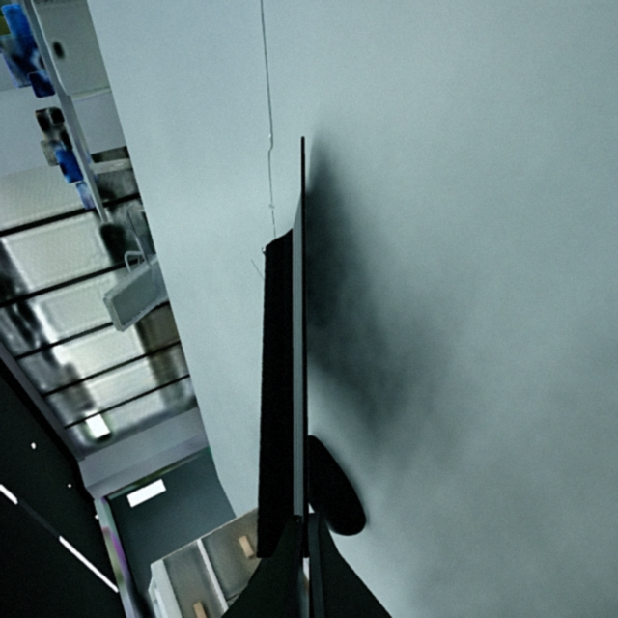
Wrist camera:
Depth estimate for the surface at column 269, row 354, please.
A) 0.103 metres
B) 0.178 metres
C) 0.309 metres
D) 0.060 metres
C)

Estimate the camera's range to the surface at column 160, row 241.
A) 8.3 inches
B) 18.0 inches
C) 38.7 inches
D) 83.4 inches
C)

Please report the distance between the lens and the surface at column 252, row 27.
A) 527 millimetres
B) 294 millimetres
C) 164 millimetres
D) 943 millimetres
B)

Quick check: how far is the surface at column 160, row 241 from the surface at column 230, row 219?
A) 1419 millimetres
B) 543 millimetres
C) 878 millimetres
B)

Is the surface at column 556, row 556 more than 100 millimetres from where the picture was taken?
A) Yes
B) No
A)

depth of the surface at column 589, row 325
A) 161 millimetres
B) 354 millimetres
A)

